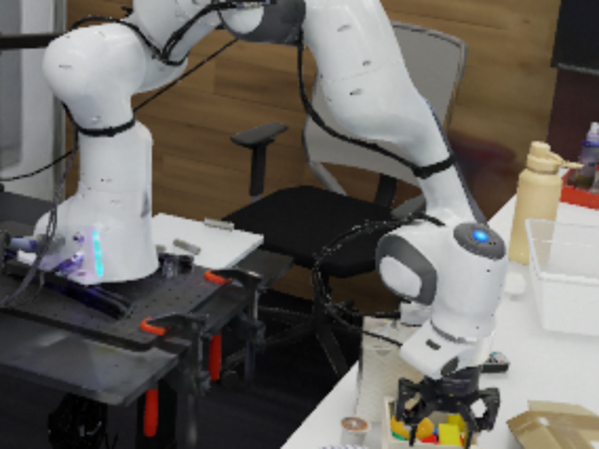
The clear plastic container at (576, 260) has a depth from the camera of 2.47 m.
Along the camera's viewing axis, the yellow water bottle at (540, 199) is 2.45 m out.
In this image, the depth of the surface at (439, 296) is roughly 1.48 m.
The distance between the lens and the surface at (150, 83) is 1.73 m.
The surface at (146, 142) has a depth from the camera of 1.75 m.
